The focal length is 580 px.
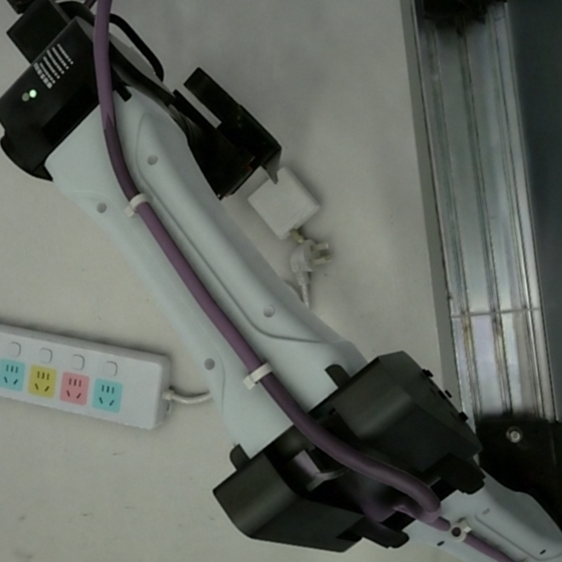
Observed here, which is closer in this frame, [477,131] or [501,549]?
[501,549]

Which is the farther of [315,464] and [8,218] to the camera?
[8,218]

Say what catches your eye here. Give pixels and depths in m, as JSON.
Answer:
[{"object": "white charger plug", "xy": [283, 208], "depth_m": 0.611}, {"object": "white power strip", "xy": [15, 350], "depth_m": 0.681}, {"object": "white power cord", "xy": [298, 258], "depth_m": 0.614}]

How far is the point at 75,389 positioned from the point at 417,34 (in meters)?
0.543

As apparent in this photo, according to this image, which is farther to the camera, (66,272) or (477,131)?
(66,272)

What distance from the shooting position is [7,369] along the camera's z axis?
687mm

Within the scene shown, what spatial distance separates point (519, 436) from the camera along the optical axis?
0.568m

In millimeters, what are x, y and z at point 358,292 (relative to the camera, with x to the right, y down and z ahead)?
(84, 13, 629)

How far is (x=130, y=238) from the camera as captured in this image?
0.272 meters

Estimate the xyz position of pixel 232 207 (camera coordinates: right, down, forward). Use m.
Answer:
(-0.055, -0.083, 0.655)

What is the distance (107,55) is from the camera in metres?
0.273

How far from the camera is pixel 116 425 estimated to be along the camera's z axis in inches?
27.23

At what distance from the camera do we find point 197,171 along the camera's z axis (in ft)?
0.996

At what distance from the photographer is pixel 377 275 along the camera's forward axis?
62.5 cm

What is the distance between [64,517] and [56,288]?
11.04 inches

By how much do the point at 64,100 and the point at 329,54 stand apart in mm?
407

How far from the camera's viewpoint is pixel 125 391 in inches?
25.77

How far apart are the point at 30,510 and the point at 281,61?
618 mm
